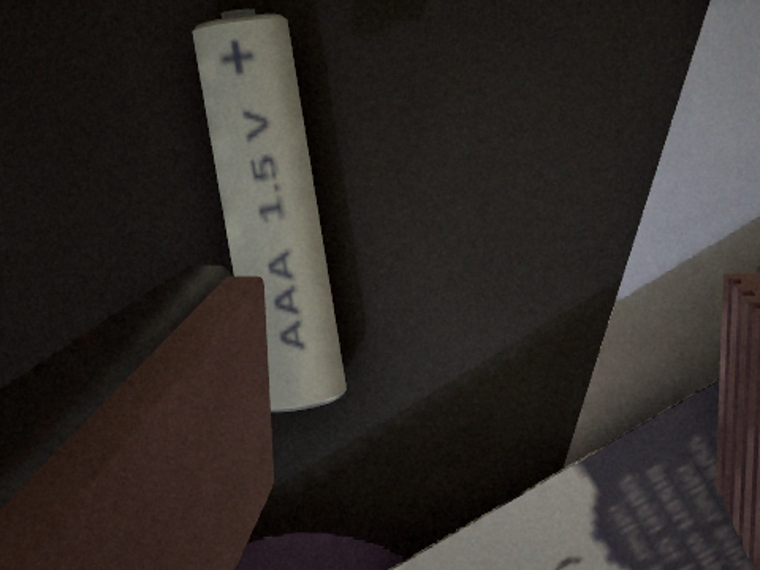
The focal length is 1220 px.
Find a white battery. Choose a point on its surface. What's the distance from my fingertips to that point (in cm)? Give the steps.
Where the fingertips would meet: pixel (493, 379), depth ~ 10.7 cm
White battery: pixel (303, 303), depth ~ 13.4 cm
Forward = object depth - fingertip depth = 13.4 - 10.7 = 2.7 cm
Right of the fingertips ~ -2.1 cm
Down from the fingertips ~ -0.6 cm
Distance = sqrt(forward**2 + right**2 + down**2) = sqrt(2.7**2 + (-2.1)**2 + (-0.6)**2) = 3.5 cm
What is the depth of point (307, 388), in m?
0.135
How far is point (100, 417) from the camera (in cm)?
6.9
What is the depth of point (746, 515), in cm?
9.5
